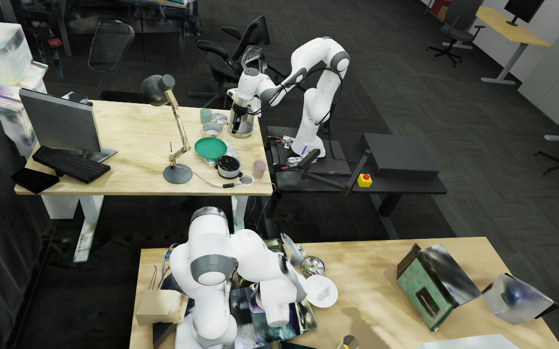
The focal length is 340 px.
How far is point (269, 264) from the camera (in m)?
0.986
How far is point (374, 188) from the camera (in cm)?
217.6
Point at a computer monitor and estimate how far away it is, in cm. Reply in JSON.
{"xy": [69, 120], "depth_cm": 158.5}
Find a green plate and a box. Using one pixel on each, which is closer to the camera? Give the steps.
Green plate: at (214, 145), depth ~ 200.5 cm
Box: at (445, 277), depth ~ 149.4 cm
Depths: 149.4 < 200.5
Closer: box
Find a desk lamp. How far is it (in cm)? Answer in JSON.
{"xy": [156, 94], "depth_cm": 156.8}
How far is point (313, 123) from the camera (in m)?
2.026
